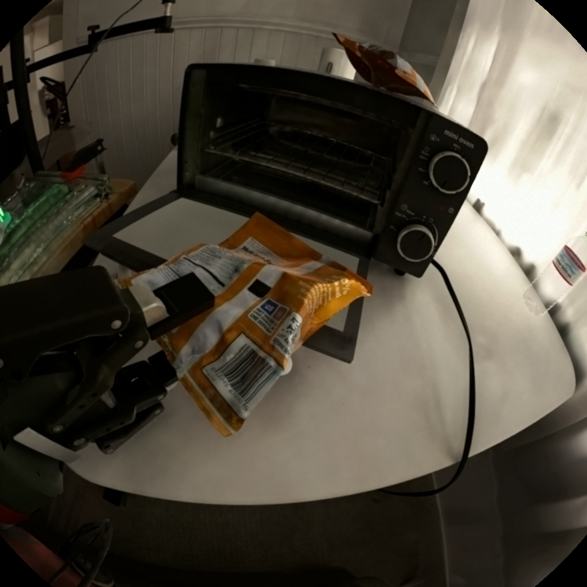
(1) Camera-to-water bottle seen at 535,294 range in cm?
Solution: Along the camera's viewing axis, the water bottle seen at 535,294 is 33.1 cm out.
(2) Camera-to-pixel 305,468 range in cm?
Solution: Along the camera's viewing axis, pixel 305,468 is 17.1 cm out.
(3) Camera-to-pixel 309,521 range in cm?
Solution: Along the camera's viewing axis, pixel 309,521 is 64.0 cm out.
(4) Camera-to-crumpled orange snack bag seen at 381,66 range in cm?
Solution: Along the camera's viewing axis, the crumpled orange snack bag seen at 381,66 is 20.1 cm out.
(5) Camera-to-pixel 398,178 range in cm?
Solution: Along the camera's viewing axis, pixel 398,178 is 24.9 cm out.
(6) Camera-to-power cable seen at 441,489 range in cm?
Solution: Along the camera's viewing axis, the power cable seen at 441,489 is 19.5 cm out.
(7) At what distance from the camera does pixel 339,175 appear in cm?
Solution: Pixel 339,175 is at a depth of 35.7 cm.
